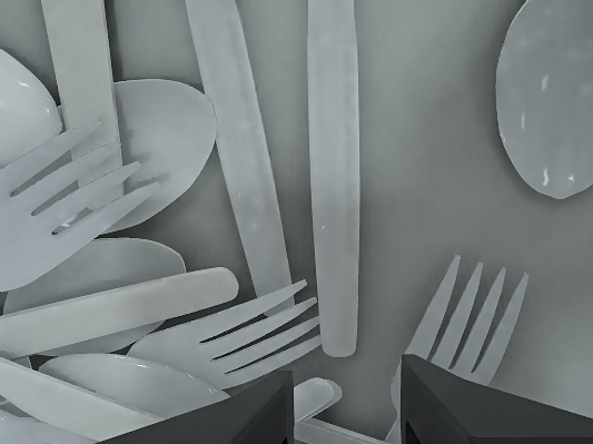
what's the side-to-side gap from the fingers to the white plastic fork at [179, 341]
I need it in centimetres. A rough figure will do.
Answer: left 4
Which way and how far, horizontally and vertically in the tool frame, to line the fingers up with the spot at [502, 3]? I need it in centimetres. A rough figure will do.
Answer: right 3, then up 7
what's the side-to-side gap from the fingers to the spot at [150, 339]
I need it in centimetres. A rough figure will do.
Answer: left 5
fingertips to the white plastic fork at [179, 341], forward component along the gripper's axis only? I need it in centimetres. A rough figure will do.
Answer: 5
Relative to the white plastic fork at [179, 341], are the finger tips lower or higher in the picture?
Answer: lower
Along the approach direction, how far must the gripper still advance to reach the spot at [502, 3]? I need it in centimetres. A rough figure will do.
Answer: 4
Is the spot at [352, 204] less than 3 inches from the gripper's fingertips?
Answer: yep
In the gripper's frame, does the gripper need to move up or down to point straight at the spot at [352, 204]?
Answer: up
